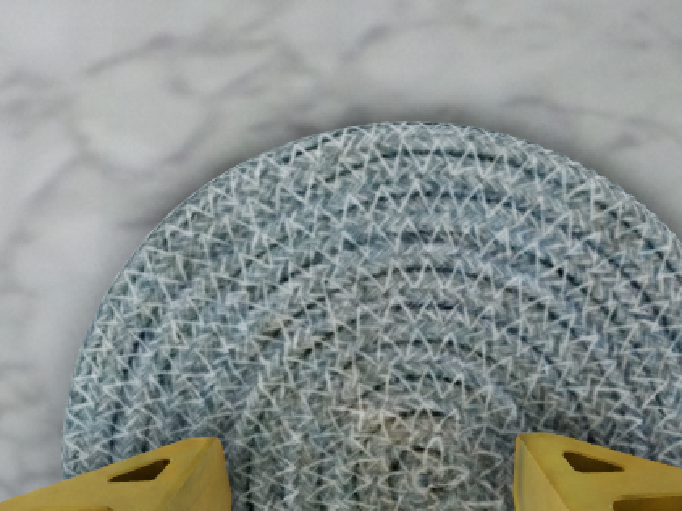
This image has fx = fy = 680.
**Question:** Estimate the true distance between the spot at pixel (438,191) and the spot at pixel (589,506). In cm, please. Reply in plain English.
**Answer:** Between the spot at pixel (438,191) and the spot at pixel (589,506), the distance is 4.4 cm.

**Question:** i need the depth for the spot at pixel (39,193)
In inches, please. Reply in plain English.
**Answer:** The range from the camera to the spot at pixel (39,193) is 4.1 in.

